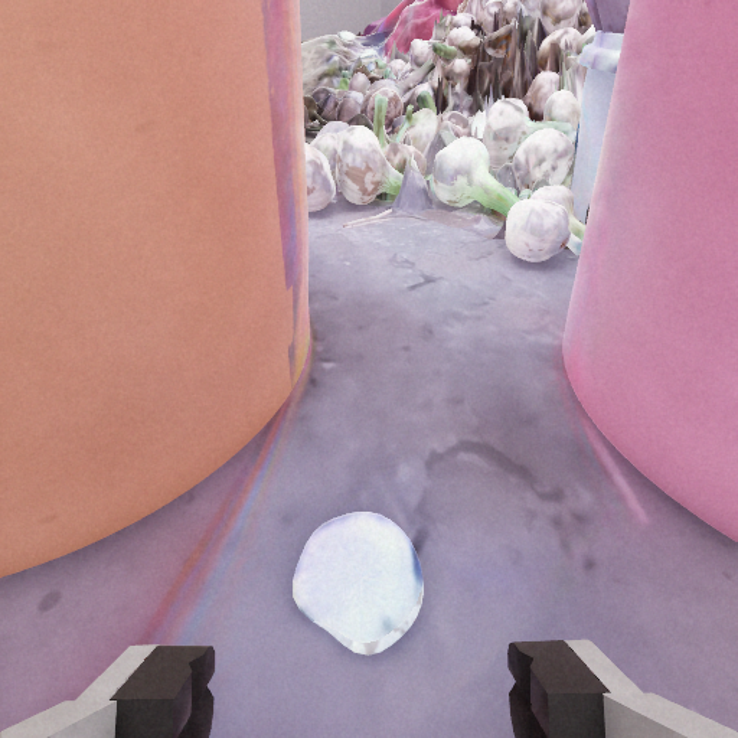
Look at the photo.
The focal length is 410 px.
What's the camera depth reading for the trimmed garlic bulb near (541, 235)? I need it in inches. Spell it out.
Twelve inches.
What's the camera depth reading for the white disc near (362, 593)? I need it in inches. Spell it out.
Five inches.
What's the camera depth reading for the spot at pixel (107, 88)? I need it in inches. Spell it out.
Three inches.
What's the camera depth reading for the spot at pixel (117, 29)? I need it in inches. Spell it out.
Three inches.
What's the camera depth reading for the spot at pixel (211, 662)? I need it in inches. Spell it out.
Three inches.
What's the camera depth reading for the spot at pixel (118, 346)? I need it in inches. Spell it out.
Four inches.
